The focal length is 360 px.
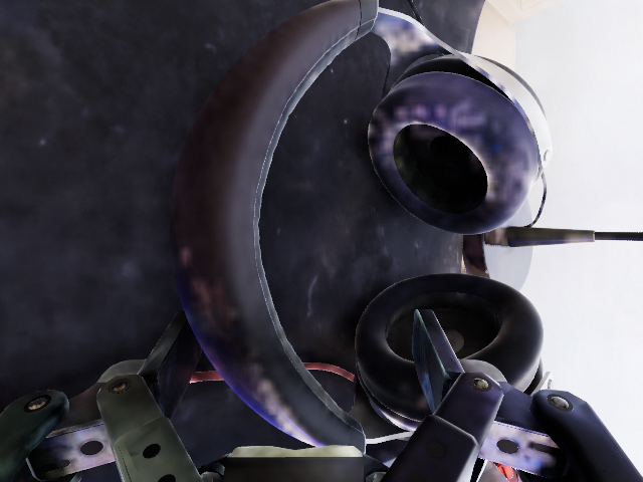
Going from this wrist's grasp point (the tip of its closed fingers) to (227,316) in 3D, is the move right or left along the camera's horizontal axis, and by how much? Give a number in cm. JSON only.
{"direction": "left", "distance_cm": 2.1}

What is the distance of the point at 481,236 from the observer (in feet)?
1.031

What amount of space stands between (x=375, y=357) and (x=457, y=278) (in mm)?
84

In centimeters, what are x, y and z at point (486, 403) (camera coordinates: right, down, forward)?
(4.3, 4.2, 9.3)

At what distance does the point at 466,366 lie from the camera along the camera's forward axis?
0.114 metres

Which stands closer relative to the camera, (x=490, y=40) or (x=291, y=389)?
(x=291, y=389)

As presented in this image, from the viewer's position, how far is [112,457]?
100 mm

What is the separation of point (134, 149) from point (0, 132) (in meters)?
0.041

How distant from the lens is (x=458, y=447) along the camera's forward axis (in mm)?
77

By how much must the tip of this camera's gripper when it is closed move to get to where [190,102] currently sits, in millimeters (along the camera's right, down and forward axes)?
(-53, -94, 6)

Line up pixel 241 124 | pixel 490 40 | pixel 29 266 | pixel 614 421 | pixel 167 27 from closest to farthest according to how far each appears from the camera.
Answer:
pixel 241 124, pixel 29 266, pixel 167 27, pixel 490 40, pixel 614 421

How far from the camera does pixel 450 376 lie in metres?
0.108

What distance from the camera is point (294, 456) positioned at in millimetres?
83

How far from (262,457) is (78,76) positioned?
14.6 cm

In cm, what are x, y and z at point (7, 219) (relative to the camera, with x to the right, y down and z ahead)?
(-10.7, -0.7, 12.3)

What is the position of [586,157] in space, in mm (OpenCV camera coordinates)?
(462, -146, 630)

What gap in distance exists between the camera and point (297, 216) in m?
0.204

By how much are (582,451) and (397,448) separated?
0.173 metres

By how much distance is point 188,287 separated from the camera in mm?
114

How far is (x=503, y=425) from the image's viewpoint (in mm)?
95

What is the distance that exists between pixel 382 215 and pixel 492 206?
0.075 meters

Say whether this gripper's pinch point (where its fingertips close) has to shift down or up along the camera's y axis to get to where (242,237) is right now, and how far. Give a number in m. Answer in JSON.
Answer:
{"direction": "up", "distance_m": 0.032}

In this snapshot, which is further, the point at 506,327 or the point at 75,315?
the point at 506,327

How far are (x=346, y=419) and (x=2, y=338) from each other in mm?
125

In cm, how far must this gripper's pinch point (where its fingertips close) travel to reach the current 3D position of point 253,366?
5.2

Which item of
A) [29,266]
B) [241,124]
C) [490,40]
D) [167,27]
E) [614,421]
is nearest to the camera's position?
[241,124]

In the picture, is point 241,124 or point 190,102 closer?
point 241,124
